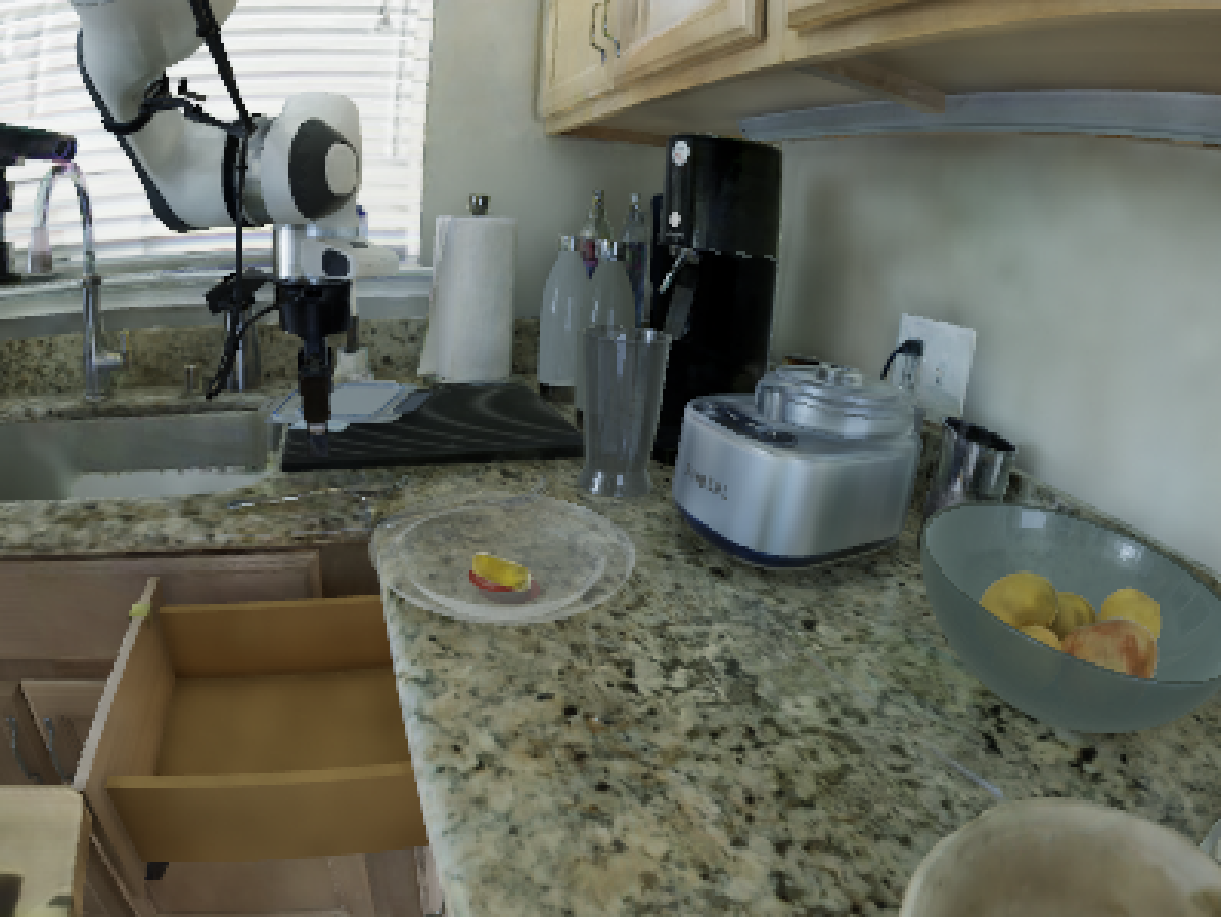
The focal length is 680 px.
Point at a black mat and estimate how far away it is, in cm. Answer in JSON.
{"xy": [523, 412], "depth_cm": 100.4}
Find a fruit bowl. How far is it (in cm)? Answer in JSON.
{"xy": [1056, 550], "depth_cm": 52.1}
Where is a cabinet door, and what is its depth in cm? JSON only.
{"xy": [673, 13], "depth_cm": 67.9}
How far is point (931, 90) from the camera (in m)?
0.569
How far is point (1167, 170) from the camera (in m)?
0.414
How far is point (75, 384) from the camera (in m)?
1.069
